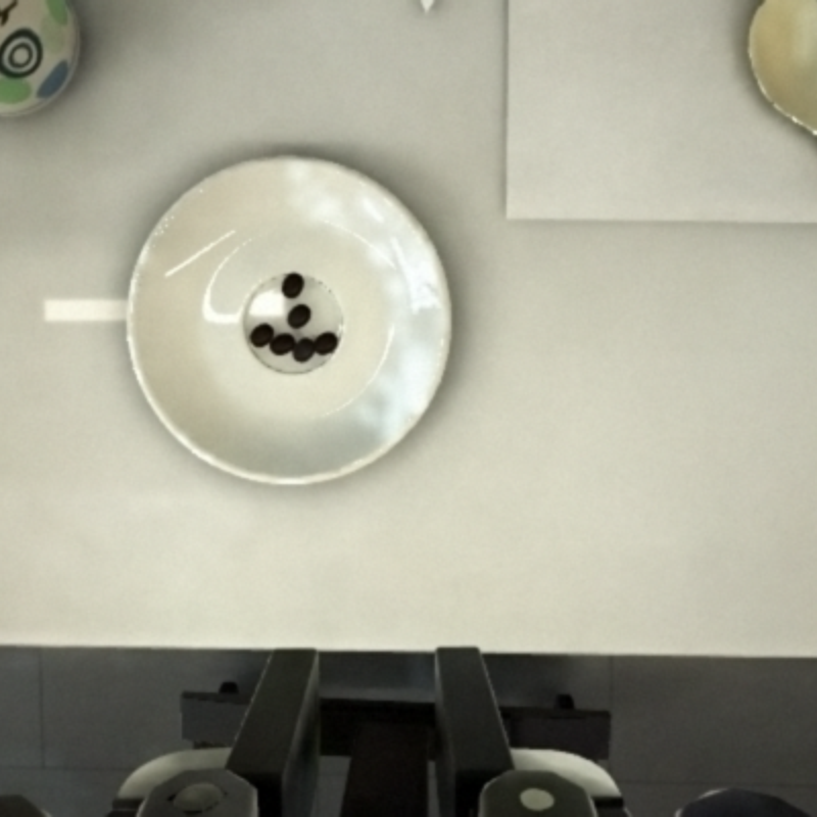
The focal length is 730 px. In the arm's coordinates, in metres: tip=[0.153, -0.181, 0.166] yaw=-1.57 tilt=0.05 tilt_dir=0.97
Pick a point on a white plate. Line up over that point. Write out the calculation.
White plate: pixel (203, 364)
Spot straight below the gripper: (406, 510)
Offset right in the image ~ -0.078 m
Offset up in the image ~ 0.058 m
Image right, in the arm's axes = (cos(yaw), sin(yaw)) = (cos(-1.57), sin(-1.57)) = (0.001, -1.000)
Image up, in the arm's axes = (-sin(yaw), cos(yaw)) = (1.000, 0.001)
Move = offset right * image right + offset up * image up = -0.078 * (0.001, -1.000) + 0.058 * (1.000, 0.001) = (0.058, 0.078) m
Target = tip + move = (0.153, -0.181) + (0.058, 0.078) = (0.211, -0.103) m
Length of the move = sqrt(0.058**2 + 0.078**2) = 0.097 m
Lined up before the move (within 0.02 m)? 0.097 >= 0.02, so no
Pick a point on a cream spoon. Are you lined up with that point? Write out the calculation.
Cream spoon: pixel (815, 50)
Spot straight below the gripper: (406, 510)
Offset right in the image ~ 0.150 m
Offset up in the image ~ 0.172 m
Image right, in the arm's axes = (cos(yaw), sin(yaw)) = (cos(-1.57), sin(-1.57)) = (0.001, -1.000)
Image up, in the arm's axes = (-sin(yaw), cos(yaw)) = (1.000, 0.001)
Move = offset right * image right + offset up * image up = 0.150 * (0.001, -1.000) + 0.172 * (1.000, 0.001) = (0.172, -0.150) m
Target = tip + move = (0.153, -0.181) + (0.172, -0.150) = (0.325, -0.331) m
Length of the move = sqrt(0.172**2 + (-0.150)**2) = 0.228 m
Lined up (within 0.02 m)? 0.228 >= 0.02, so no
